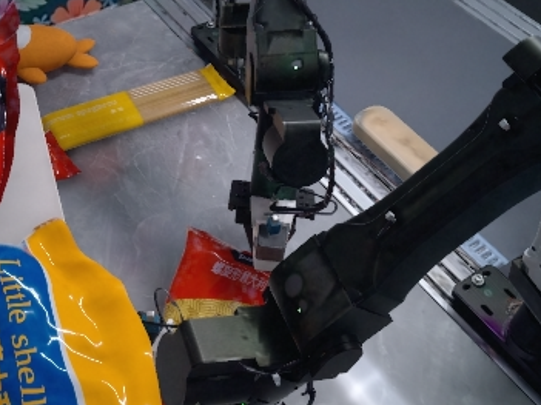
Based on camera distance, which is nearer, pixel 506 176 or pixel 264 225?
pixel 506 176

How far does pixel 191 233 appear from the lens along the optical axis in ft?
2.555

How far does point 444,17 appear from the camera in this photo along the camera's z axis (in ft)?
4.134

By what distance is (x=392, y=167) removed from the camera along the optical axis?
37.85 inches

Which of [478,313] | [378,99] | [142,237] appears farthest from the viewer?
[378,99]

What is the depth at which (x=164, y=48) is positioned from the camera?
1125mm

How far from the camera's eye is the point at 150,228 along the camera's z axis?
0.877 meters

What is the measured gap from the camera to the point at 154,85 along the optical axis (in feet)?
3.398

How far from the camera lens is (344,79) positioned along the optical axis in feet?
3.667

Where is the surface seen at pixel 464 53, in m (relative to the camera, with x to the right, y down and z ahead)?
(0.341, -0.263, 1.192)

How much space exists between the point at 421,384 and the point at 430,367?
26mm

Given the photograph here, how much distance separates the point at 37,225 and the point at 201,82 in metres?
0.653

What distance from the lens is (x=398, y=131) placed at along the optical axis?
98.2 cm

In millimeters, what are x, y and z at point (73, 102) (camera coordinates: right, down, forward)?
(-301, -153, 1022)

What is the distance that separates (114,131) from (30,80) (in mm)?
162

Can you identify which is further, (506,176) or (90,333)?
(506,176)
